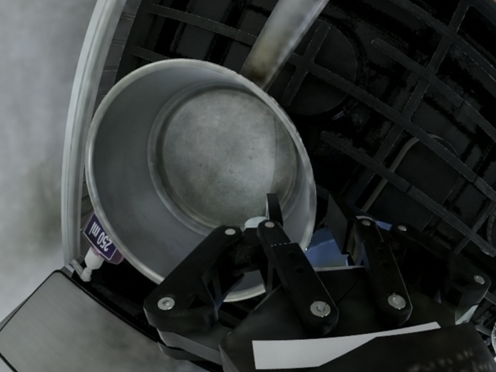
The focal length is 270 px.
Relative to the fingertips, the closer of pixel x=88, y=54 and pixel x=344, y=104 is pixel x=344, y=104.
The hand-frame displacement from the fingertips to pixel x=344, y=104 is 2.7 inches right, 2.3 inches up and 5.4 inches forward.
